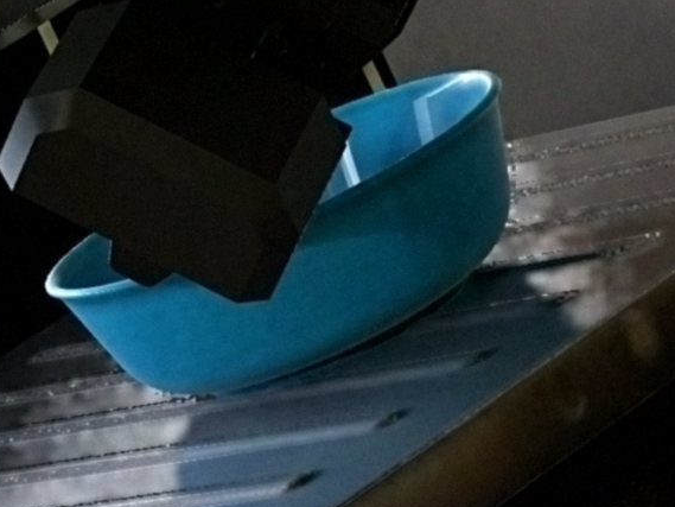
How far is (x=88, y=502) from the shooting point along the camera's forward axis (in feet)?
3.635

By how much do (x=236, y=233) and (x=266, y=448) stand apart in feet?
0.389

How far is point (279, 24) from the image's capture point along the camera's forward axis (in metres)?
1.080

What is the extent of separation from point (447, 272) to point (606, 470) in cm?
10.5

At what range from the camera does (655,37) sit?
1.381m

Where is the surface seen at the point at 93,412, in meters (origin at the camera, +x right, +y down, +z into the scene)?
(-0.060, 0.039, 1.197)

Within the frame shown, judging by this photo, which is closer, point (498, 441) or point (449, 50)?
point (498, 441)

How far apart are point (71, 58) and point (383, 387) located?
140 millimetres

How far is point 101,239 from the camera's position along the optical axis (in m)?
1.184

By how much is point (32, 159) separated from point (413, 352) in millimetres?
156

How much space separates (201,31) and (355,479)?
0.099 m

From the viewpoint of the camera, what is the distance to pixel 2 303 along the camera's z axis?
1482 millimetres

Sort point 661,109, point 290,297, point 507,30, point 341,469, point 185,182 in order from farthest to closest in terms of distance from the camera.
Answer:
point 507,30
point 661,109
point 290,297
point 341,469
point 185,182

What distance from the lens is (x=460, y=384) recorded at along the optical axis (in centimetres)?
105.8

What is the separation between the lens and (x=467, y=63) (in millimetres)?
1451

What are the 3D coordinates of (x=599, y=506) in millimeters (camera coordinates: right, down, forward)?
(65, 62, 1210)

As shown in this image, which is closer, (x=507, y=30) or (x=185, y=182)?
(x=185, y=182)

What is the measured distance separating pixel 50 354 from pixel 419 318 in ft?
0.595

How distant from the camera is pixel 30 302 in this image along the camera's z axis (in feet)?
4.882

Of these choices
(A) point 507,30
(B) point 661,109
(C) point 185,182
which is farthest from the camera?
(A) point 507,30

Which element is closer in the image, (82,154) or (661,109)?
(82,154)

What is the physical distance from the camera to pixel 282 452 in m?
1.071

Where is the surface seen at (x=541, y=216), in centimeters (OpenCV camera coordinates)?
(4.9, -0.9, 117.5)
